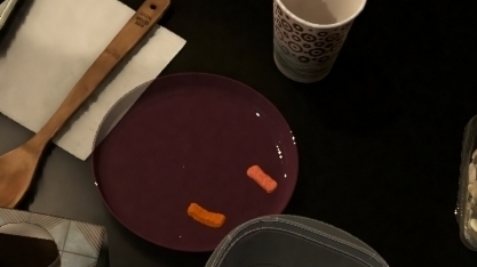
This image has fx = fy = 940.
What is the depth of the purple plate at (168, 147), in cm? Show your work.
Real size ≈ 18.4 cm
Edge pixels: (106, 206), (278, 111)
Apparent size = √((278 − 106)² + (206 − 111)²) = 196 px
Distance = focal length × real size ÷ apparent size = 940 × 18.4 ÷ 196 = 88.2 cm
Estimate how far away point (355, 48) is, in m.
0.97
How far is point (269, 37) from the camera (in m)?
0.96
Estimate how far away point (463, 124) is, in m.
0.96
